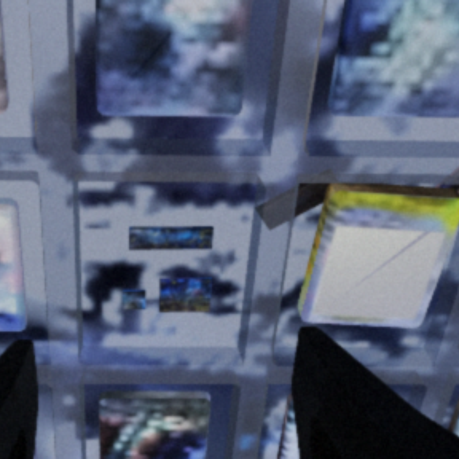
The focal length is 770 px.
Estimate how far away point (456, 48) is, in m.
0.132
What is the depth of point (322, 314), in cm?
15.9
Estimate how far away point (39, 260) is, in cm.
15.9
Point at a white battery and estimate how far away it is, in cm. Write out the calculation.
Location: (376, 276)
Edge pixels: (314, 238), (441, 270)
Span in pixels = √((441 − 314)² + (270 − 238)²) = 131 px
Real span ≈ 2.7 cm
Distance = focal length × real span / span in pixels = 770 × 2.7 / 131 = 15.9 cm
